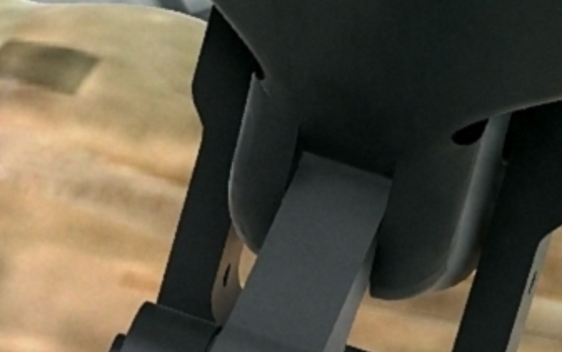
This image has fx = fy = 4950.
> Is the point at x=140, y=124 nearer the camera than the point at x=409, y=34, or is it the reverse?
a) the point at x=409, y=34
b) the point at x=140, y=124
a)
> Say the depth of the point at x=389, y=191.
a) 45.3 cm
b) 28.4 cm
a)
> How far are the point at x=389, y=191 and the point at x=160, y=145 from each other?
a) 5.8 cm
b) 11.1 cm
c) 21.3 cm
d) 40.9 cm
b)
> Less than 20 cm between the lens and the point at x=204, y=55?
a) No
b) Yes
a)
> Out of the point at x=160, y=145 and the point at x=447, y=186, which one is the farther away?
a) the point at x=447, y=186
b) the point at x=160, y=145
b)
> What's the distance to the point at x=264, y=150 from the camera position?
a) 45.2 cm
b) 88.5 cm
a)
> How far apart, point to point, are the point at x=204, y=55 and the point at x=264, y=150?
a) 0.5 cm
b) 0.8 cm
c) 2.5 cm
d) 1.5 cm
c)
